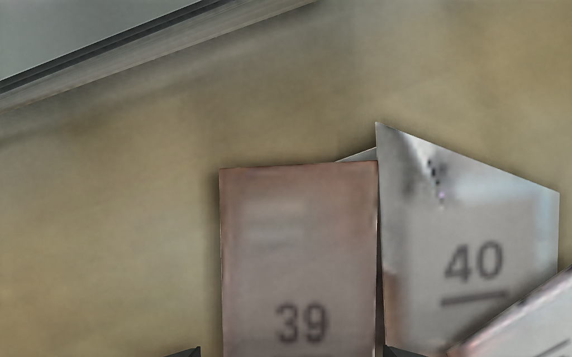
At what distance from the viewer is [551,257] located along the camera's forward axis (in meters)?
0.12

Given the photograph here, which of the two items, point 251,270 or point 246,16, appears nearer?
point 246,16

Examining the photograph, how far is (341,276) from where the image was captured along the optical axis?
0.364 feet

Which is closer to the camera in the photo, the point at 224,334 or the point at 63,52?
the point at 63,52

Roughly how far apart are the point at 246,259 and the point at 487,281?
5.1 centimetres

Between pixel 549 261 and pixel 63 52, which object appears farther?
pixel 549 261

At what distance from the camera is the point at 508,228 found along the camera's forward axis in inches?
4.53

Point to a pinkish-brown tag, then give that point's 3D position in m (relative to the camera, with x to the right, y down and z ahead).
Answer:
(276, 281), at (-0.002, 0.021, 0.111)

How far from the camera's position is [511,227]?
115 millimetres

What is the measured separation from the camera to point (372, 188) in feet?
0.35

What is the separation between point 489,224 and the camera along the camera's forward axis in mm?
114

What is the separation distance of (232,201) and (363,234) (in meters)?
0.03

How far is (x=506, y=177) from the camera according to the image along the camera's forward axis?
0.11 meters

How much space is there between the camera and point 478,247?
0.12 meters

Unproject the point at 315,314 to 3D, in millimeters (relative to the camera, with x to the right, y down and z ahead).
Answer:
(6, 28, 113)

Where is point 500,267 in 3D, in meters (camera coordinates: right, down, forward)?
(0.045, 0.019, 0.116)

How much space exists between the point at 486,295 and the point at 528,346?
1.4cm

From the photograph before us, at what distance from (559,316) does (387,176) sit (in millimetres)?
49
